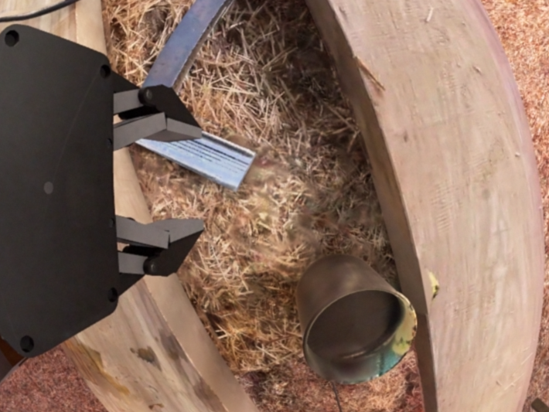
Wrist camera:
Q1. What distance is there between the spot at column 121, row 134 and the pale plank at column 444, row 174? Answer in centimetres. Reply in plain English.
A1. Roughly 22.4 cm.

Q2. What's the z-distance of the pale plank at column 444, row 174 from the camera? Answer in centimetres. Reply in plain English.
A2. It's about 19.5 cm away.

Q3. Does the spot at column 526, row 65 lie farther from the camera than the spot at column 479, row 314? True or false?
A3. true

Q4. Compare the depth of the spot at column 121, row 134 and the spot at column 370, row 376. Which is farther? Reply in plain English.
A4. I think the spot at column 370, row 376.

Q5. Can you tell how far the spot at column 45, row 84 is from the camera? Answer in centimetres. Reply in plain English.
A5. Estimated at 4.6 cm.

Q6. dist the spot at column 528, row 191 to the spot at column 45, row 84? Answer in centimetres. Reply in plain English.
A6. Somewhere around 35.1 cm.

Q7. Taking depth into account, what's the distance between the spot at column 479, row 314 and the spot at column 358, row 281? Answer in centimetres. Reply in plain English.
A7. Around 15.7 cm.

